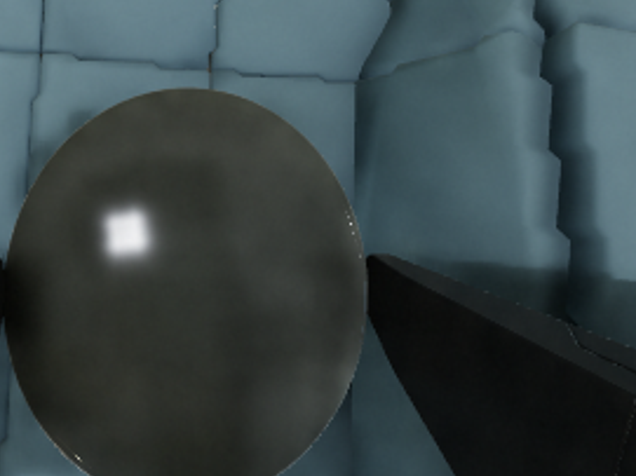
Estimate the real-world distance between pixel (538, 359) and pixel (411, 139). [centimeters] -> 7 centimetres.
Estimate the real-world distance between pixel (472, 390) and pixel (163, 153). [centimeters] -> 6 centimetres.
Estimate the real-world distance between pixel (336, 378) and pixel (580, 432). [centimeters] -> 4 centimetres.
